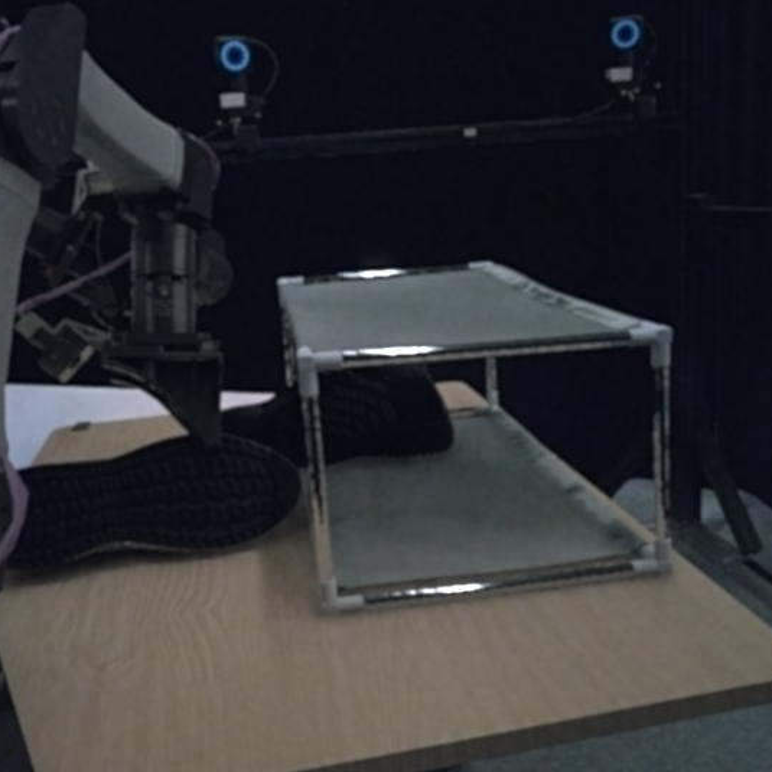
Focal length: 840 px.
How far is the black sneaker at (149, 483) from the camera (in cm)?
72.9
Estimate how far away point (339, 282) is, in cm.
103.5
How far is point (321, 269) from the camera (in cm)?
211.1
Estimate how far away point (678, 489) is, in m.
2.068
